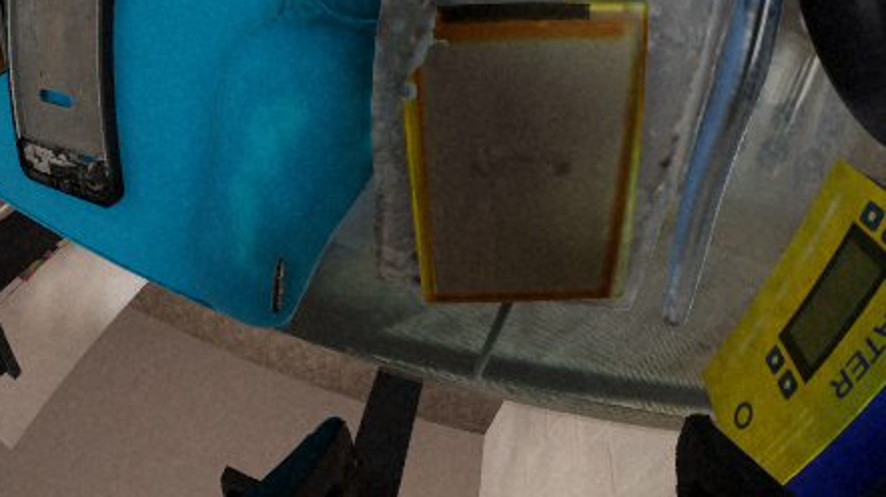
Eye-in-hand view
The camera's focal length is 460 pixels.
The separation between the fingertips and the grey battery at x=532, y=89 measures 84 mm.
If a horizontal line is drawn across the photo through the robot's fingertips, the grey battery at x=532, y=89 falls above it.
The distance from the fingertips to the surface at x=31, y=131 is 232 mm.
